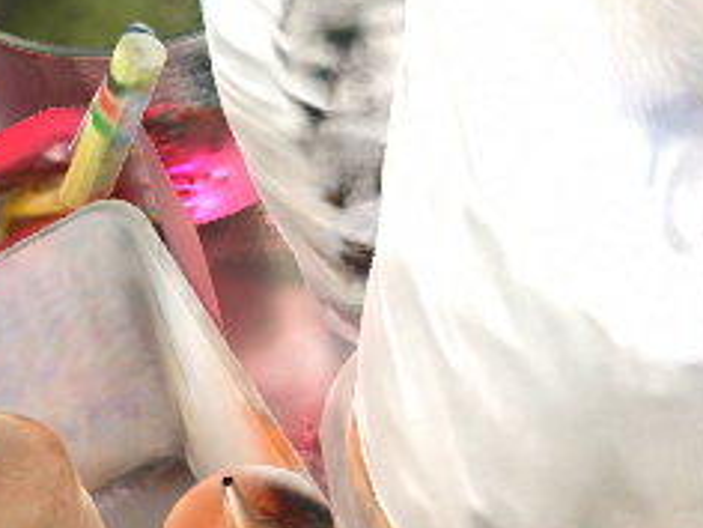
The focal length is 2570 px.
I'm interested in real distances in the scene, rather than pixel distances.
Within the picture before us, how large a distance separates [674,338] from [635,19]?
0.072 m

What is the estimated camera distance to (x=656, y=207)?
1.793 ft

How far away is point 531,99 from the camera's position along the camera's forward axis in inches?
22.73

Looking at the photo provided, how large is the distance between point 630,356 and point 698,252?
0.037 metres

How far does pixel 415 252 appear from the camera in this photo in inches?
25.59

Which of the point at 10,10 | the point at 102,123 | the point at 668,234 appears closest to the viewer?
the point at 668,234

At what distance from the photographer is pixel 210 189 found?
36.89 inches

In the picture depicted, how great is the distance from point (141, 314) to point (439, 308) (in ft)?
0.723

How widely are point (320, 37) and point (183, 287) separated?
0.090 m

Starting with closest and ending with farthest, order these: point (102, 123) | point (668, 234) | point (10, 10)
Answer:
point (668, 234)
point (102, 123)
point (10, 10)

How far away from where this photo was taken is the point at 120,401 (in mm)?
866

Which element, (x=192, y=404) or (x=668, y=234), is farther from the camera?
(x=192, y=404)

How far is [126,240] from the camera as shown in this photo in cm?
81.3

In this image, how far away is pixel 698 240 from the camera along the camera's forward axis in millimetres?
534

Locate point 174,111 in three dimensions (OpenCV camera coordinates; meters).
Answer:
(-0.061, -0.053, 0.897)

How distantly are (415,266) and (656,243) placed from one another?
11.4 centimetres

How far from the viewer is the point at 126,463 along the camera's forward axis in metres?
0.886

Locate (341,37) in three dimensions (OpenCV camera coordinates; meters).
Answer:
(-0.003, -0.066, 0.753)

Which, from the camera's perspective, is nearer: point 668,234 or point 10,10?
point 668,234

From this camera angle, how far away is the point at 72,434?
86.4cm

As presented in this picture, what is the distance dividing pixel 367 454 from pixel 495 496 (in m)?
0.083

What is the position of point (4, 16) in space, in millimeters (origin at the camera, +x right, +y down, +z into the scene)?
(-133, -95, 996)
